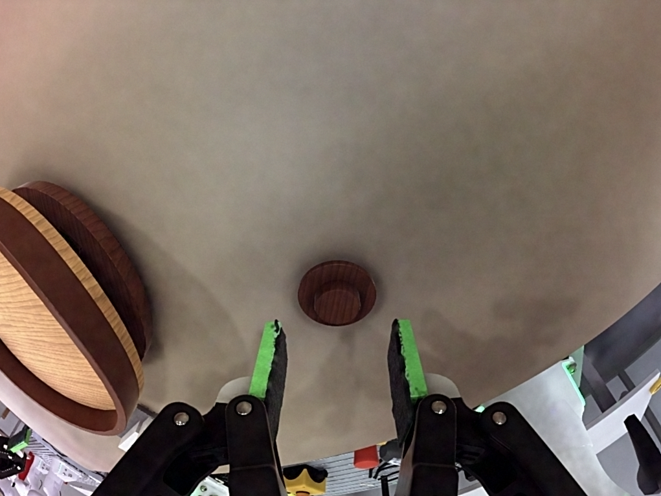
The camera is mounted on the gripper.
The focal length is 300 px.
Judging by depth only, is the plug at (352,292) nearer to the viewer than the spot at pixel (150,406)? yes
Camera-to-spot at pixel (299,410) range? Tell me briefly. The depth is 22.0 centimetres.
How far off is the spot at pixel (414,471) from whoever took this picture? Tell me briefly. Roughly 5.7 centimetres from the viewpoint.
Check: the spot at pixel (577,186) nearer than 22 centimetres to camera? yes
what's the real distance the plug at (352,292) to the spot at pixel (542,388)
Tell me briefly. Close to 35.6 centimetres.
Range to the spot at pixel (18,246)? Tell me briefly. Approximately 7.7 centimetres.
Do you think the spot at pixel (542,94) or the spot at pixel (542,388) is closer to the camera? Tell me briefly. The spot at pixel (542,94), I think.
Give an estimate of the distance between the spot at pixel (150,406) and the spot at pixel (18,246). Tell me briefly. ~22.5 centimetres
